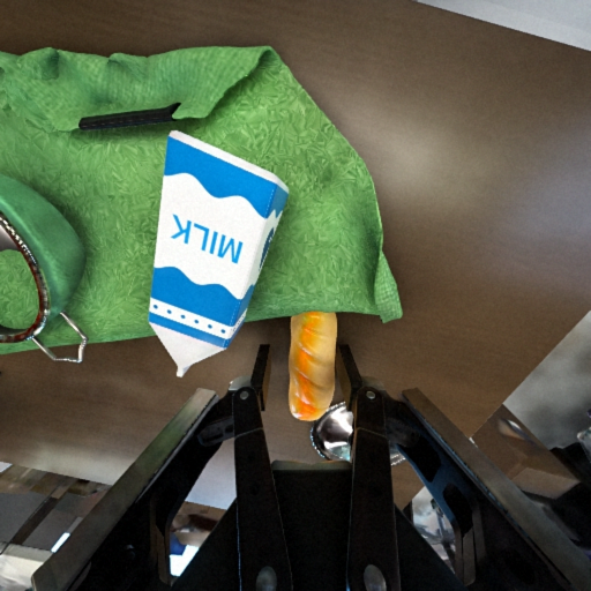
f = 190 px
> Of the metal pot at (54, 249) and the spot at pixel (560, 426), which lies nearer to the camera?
metal pot at (54, 249)
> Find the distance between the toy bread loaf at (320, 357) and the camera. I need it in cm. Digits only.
11.5
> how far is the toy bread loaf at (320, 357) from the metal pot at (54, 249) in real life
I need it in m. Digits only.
0.155
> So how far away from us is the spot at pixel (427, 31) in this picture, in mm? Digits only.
79
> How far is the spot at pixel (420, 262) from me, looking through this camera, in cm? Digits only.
11.4
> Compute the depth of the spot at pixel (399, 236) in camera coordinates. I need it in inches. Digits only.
4.3
